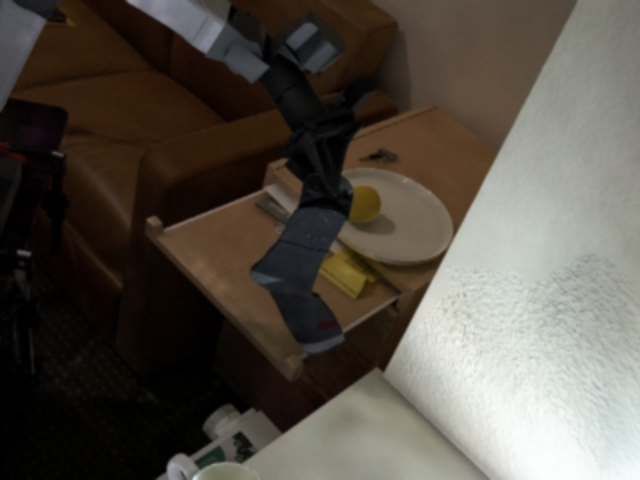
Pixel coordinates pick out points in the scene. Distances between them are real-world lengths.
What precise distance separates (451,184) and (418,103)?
39.3 centimetres

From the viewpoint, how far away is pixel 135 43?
7.317ft

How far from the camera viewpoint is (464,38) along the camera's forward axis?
1708 millimetres

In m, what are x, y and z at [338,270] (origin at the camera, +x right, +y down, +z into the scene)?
(0.032, 0.053, 1.309)

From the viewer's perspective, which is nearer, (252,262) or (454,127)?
(252,262)

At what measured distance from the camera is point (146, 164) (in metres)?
1.441

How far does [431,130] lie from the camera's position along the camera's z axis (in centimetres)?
169.5

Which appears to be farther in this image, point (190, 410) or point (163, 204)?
point (190, 410)

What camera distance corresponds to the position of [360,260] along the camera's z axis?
135.2 centimetres

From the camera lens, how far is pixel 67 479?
1644 millimetres

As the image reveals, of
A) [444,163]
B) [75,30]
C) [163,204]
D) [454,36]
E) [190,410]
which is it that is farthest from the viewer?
[75,30]

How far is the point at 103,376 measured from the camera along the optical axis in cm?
185.4

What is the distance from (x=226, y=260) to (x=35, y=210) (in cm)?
31.3

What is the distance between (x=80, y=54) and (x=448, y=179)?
113.1cm

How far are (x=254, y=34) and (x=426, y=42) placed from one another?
931 mm

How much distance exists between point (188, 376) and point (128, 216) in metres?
0.491

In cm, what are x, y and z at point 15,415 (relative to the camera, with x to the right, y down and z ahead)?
(-69.7, 40.2, 172.6)

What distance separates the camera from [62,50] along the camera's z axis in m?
2.044

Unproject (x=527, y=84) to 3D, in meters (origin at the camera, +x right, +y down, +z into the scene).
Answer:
(0.467, -0.350, 1.636)

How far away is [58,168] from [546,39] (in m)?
1.027

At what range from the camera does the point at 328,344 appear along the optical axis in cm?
105.6

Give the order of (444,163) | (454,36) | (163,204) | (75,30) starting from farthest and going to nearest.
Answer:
(75,30)
(454,36)
(444,163)
(163,204)

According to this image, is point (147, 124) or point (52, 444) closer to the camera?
point (52, 444)
